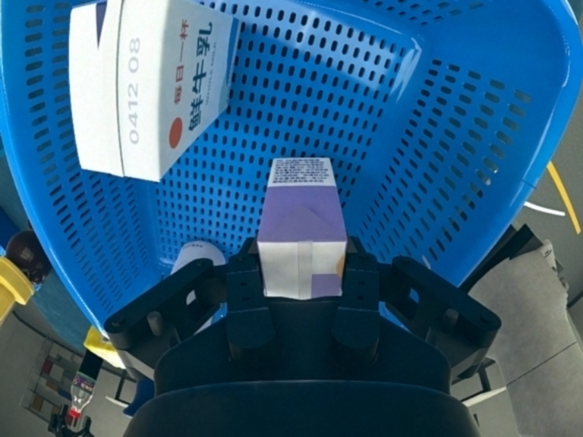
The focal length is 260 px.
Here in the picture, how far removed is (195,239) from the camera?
24.8 centimetres

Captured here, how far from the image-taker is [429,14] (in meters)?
0.093

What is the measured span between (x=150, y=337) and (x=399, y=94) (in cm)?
19.4

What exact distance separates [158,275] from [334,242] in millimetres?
235

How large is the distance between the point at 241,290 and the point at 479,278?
33.7 cm

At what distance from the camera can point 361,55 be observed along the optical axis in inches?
5.46

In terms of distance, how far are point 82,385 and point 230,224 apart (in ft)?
2.173

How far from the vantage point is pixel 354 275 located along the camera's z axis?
0.089m

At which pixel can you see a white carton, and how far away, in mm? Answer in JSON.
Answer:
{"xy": [173, 53], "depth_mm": 62}

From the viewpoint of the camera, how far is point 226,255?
25.6 centimetres

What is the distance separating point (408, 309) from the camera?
102mm

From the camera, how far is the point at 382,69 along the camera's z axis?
144 mm

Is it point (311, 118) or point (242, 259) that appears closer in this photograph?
point (242, 259)

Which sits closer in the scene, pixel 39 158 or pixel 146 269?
pixel 39 158

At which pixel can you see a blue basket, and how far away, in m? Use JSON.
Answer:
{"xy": [502, 37], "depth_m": 0.070}

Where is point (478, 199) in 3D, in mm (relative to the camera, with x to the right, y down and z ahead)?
(92, -9, 103)

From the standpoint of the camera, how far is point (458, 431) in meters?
0.020

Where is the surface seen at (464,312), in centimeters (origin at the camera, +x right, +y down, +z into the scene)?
(5.8, 3.2, 6.8)

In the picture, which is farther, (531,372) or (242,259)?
(531,372)
